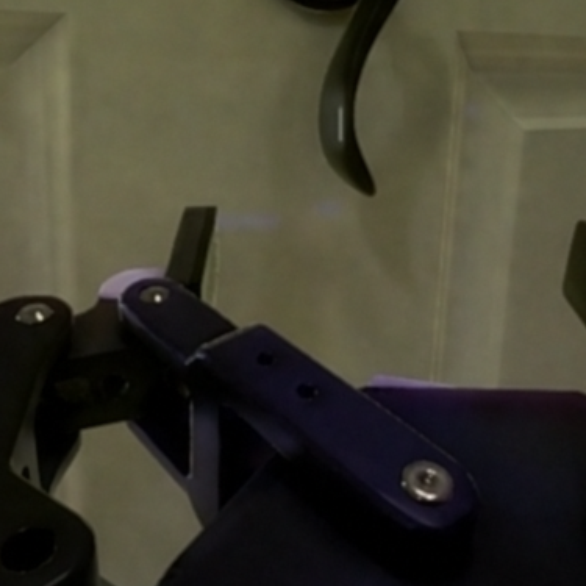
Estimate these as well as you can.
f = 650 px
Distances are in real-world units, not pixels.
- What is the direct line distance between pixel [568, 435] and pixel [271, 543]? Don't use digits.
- four centimetres
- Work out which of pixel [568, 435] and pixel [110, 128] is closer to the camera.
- pixel [568, 435]
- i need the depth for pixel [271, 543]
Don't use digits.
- eight centimetres
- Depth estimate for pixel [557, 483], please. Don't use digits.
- nine centimetres
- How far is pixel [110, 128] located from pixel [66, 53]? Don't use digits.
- three centimetres
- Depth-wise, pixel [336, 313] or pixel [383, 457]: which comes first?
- pixel [383, 457]
